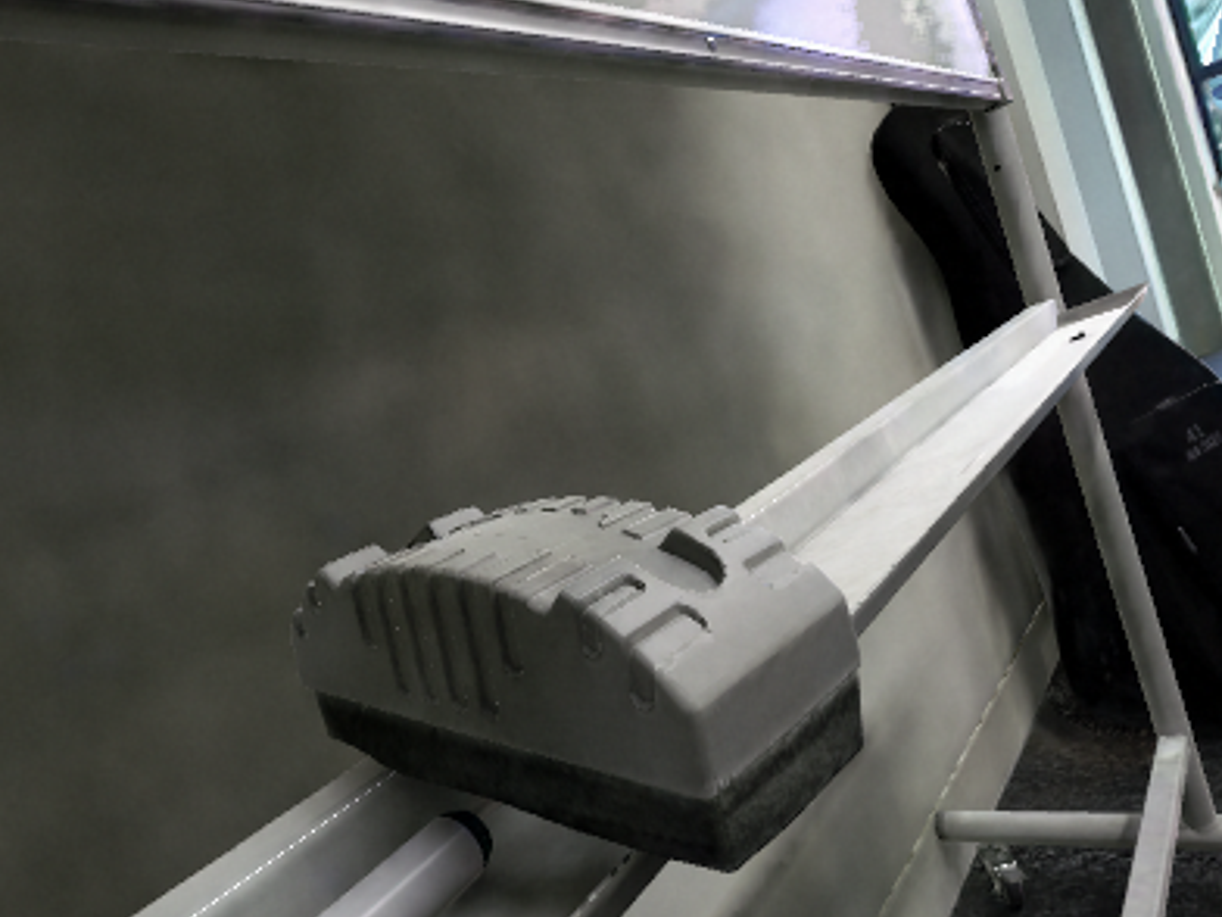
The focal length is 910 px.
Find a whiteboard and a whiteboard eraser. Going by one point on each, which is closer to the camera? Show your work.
Whiteboard: at (771, 35), depth: about 45.9 cm
Whiteboard eraser: at (587, 700), depth: about 16.4 cm
Depths: 16.4 < 45.9
Closer to the camera: whiteboard eraser
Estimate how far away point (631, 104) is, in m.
0.968
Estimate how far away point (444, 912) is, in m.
0.205
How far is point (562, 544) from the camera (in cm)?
19.2
